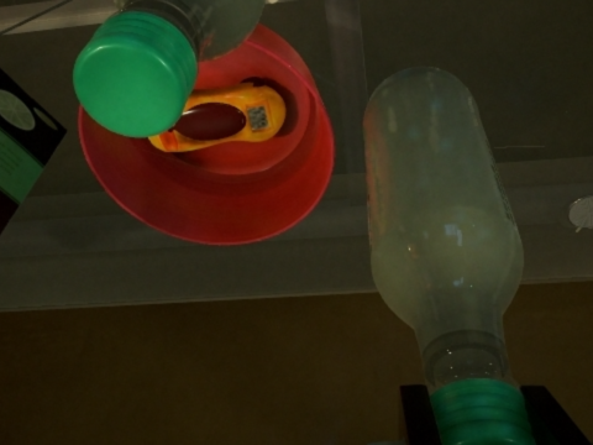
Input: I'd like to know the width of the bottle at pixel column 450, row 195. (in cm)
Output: About 4.5 centimeters.
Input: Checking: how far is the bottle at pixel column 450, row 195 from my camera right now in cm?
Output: About 18.6 centimeters.
